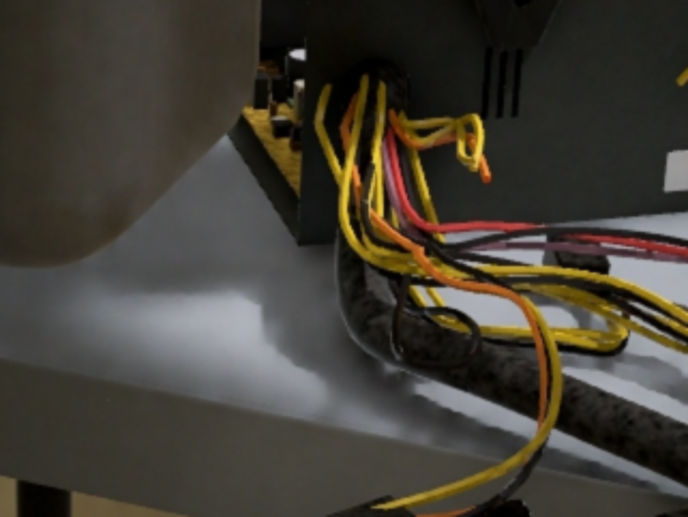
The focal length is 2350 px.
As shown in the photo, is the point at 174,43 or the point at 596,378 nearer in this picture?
the point at 174,43

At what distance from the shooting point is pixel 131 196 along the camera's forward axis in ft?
1.34

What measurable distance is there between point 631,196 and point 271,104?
12.8 cm

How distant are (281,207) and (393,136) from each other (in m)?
0.07

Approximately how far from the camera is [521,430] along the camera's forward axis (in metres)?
0.63

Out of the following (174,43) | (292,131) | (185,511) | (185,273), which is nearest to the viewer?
(174,43)

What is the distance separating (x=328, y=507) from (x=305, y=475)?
0.036 feet

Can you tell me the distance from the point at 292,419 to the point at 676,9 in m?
0.19

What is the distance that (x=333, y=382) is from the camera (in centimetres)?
64.8

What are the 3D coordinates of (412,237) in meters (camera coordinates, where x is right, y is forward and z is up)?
(0.019, 0.641, 0.006)

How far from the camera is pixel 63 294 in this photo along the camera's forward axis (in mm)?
689

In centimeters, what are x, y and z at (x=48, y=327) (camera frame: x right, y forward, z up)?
(-8.4, 67.0, -2.0)

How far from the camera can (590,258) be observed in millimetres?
694

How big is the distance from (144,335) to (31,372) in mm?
35

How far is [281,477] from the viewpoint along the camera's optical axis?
2.097 feet

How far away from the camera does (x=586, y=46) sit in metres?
0.72

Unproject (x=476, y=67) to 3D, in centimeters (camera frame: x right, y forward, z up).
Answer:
(4.1, 71.5, 5.8)

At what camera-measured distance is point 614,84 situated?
2.401 ft

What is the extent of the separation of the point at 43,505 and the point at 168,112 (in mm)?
687

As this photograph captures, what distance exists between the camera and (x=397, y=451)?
0.62m

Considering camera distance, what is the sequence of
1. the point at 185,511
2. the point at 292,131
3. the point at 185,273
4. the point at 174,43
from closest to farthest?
the point at 174,43 < the point at 185,511 < the point at 185,273 < the point at 292,131

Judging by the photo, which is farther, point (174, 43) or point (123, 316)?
point (123, 316)

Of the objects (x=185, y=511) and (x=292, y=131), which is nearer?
(x=185, y=511)
